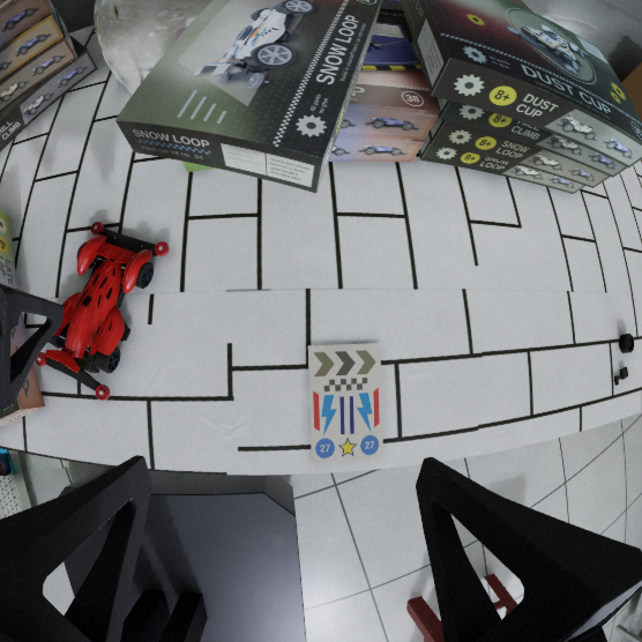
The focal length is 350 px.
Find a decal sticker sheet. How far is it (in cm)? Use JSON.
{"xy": [340, 416], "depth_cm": 27.9}
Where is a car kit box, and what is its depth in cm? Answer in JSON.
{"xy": [341, 151], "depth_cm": 29.6}
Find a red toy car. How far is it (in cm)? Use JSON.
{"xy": [95, 320], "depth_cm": 26.9}
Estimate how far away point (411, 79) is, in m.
0.235
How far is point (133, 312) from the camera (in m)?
0.295
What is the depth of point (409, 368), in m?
0.286
